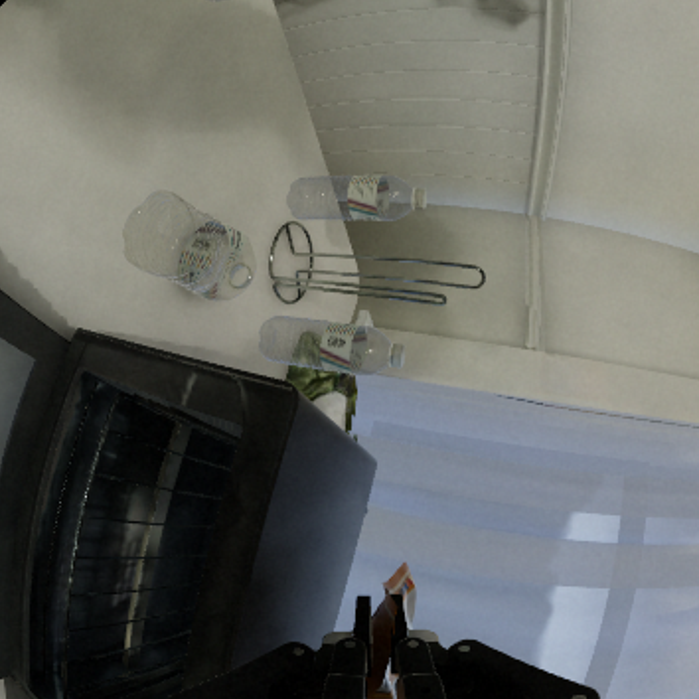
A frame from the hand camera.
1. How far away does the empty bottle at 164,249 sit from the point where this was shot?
8.0 inches
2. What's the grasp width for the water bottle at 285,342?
2.3 inches
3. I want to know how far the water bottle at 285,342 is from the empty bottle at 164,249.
9.6 inches
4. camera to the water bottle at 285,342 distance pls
17.4 inches
